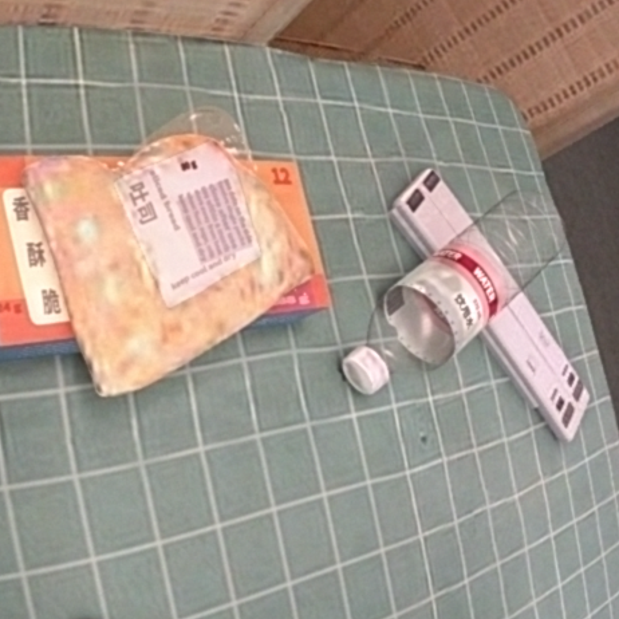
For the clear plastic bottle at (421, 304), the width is 0.062 metres.
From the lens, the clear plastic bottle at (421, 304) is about 0.430 metres away.
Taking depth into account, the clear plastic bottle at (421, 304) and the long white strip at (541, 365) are 0.191 metres apart.
